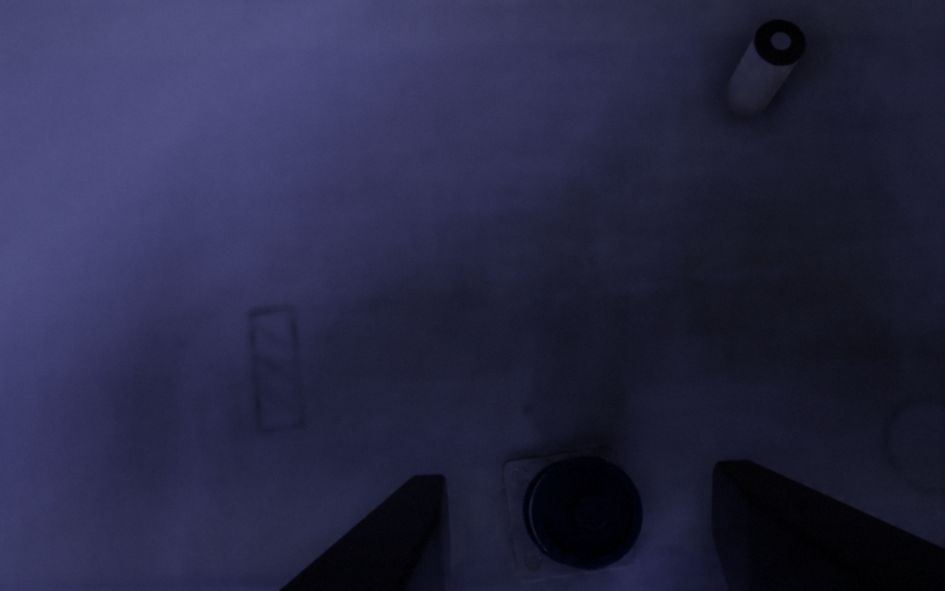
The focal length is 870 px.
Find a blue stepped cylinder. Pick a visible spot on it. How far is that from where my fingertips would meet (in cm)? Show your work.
Where the fingertips would meet: pixel (579, 508), depth ~ 10.8 cm
Blue stepped cylinder: pixel (574, 515), depth ~ 10.5 cm
Ahead = object depth - fingertip depth = 10.5 - 10.8 = -0.3 cm
Right of the fingertips ~ -0.1 cm
Down from the fingertips ~ 0.0 cm
Distance = sqrt(ahead**2 + right**2 + down**2) = sqrt((-0.3)**2 + (-0.1)**2 + 0.0**2) = 0.3 cm
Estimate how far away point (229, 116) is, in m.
0.15
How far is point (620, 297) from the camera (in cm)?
13.9
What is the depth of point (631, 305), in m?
0.14
